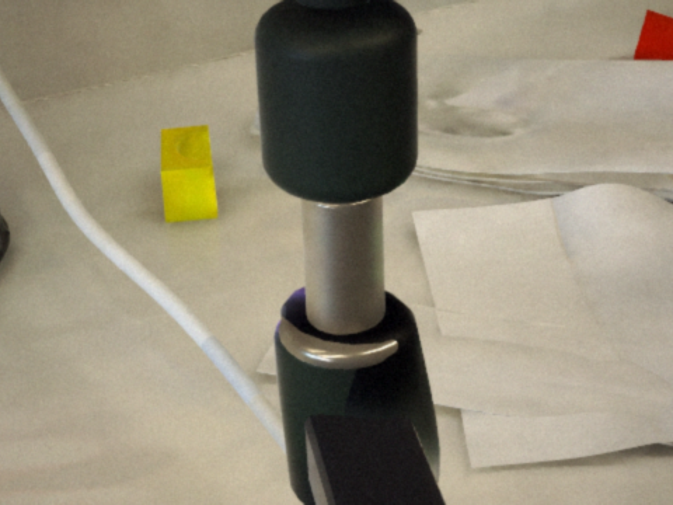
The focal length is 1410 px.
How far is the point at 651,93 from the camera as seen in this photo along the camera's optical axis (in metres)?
0.903

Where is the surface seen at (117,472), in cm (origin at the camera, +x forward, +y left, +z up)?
(59.4, 9.2, -9.2)

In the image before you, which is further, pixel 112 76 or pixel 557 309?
pixel 112 76

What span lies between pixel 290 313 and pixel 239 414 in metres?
0.366

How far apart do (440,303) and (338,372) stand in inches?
17.45

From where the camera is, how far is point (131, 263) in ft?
1.929

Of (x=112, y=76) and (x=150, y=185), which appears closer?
(x=150, y=185)

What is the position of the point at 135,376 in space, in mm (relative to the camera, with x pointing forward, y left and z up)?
(658, 94, -58)

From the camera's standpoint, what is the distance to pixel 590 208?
767 millimetres

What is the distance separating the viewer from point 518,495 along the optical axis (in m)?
0.570

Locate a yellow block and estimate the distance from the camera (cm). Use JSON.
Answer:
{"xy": [180, 204], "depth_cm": 79.0}

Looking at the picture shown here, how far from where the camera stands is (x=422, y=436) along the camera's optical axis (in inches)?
10.50

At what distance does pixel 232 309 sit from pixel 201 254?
0.063m

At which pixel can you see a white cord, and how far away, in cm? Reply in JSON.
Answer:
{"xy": [206, 341], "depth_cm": 55.6}

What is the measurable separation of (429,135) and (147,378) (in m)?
0.302

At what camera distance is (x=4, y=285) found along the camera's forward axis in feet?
2.424

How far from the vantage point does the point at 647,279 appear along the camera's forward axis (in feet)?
2.332

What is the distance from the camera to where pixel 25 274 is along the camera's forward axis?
0.749 meters

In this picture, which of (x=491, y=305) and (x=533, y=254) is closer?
(x=491, y=305)
